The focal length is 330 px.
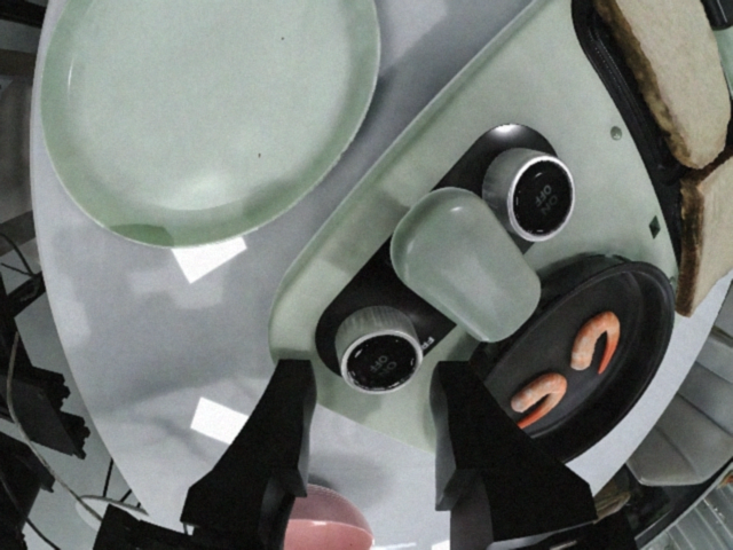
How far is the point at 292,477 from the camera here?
0.279ft

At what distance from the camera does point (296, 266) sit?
131 mm

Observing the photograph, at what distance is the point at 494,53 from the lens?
99mm

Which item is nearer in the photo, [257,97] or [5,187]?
[257,97]

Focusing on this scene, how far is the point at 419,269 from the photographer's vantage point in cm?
8.1

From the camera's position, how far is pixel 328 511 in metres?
0.211

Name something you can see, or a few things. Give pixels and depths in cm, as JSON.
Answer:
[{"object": "shrimp", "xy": [581, 342], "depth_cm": 16.6}]

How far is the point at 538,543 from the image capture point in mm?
61

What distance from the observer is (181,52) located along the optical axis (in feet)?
0.400

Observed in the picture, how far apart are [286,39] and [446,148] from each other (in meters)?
0.097

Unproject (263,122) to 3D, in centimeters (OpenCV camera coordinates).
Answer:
(-5.0, -7.4, 14.5)

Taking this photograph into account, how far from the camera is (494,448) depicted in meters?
0.081

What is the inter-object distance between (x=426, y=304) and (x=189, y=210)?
0.419ft

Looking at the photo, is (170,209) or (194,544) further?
(170,209)

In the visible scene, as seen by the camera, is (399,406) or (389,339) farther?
(399,406)

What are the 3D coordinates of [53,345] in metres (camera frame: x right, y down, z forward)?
(-1.358, 0.305, 0.968)

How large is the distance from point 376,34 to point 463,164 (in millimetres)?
72

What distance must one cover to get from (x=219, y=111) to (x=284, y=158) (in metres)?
0.042
